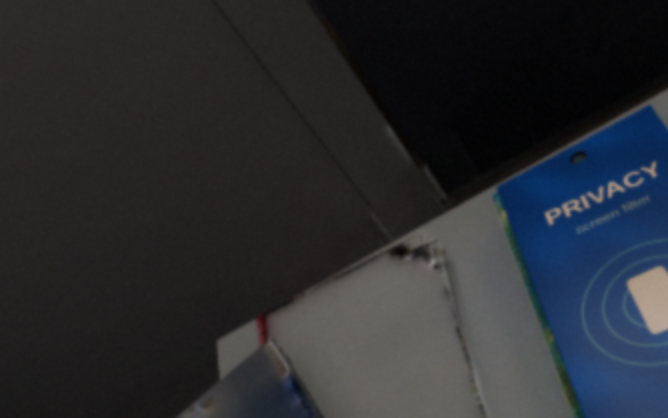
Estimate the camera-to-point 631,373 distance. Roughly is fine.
34 centimeters

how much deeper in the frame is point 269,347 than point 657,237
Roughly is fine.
8 centimeters

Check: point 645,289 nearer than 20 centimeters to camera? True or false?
false

